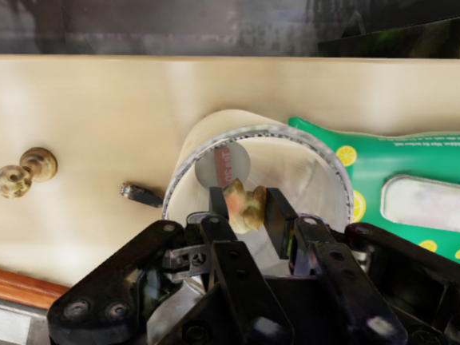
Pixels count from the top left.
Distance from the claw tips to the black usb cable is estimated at 4.8 inches.
